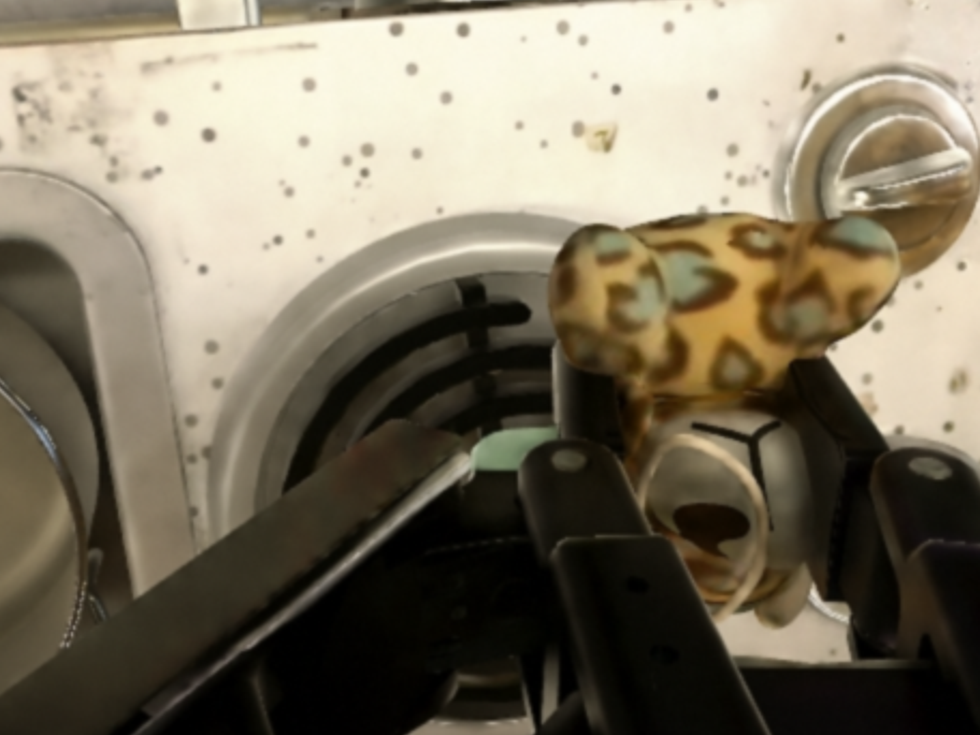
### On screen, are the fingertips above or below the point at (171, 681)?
above

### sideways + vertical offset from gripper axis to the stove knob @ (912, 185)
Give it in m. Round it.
right: 0.06, up: 0.01

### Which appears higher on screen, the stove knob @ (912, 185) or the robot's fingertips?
the stove knob @ (912, 185)

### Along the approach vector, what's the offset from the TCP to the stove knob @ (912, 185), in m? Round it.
0.09

